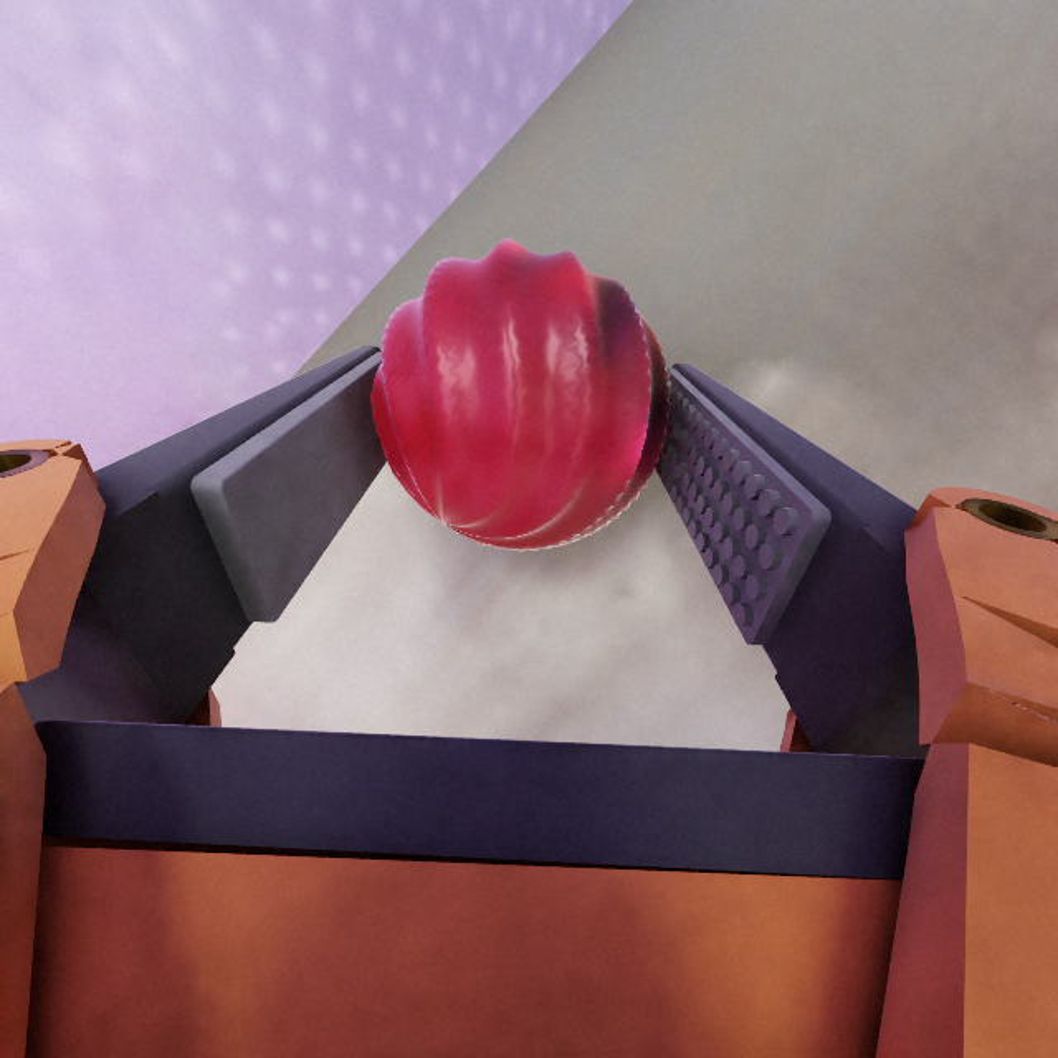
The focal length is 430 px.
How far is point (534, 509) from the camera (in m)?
0.07
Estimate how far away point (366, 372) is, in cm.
8.0
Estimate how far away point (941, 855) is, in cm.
1.5
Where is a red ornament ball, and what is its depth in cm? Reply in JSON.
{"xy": [503, 374], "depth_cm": 6.3}
